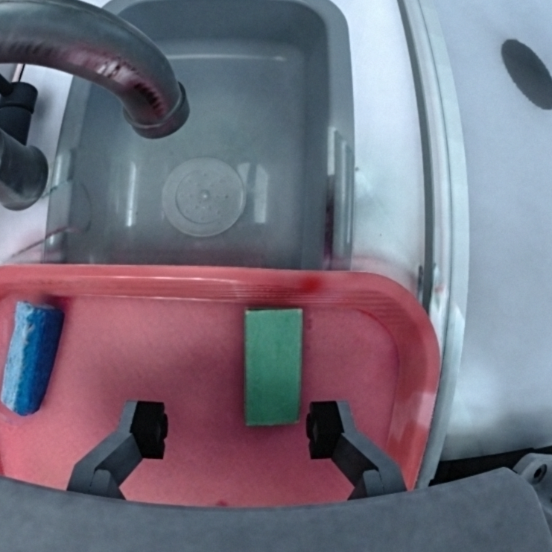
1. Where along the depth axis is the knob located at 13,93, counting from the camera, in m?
Roughly 0.138 m.
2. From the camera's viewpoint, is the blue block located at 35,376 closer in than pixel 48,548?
no
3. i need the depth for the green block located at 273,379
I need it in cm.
It's roughly 16.8 cm from the lens.
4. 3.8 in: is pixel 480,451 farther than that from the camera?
yes
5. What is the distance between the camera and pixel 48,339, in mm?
The camera is 155 mm from pixel 48,339.
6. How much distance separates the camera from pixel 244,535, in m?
Somewhere near 0.068 m.
